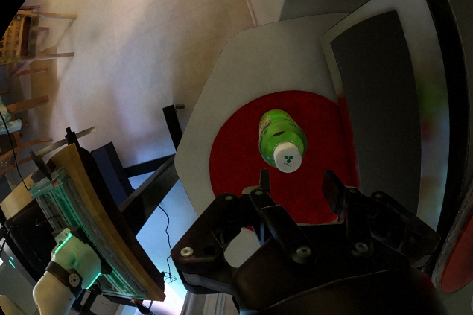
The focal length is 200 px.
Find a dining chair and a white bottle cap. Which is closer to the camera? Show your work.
Dining chair: at (65, 55), depth ≈ 78.6 cm
White bottle cap: at (290, 157), depth ≈ 21.4 cm
Compare the depths: 21.4 < 78.6
Answer: white bottle cap
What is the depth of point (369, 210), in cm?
12.0
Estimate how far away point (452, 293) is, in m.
0.237
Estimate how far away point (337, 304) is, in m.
0.036
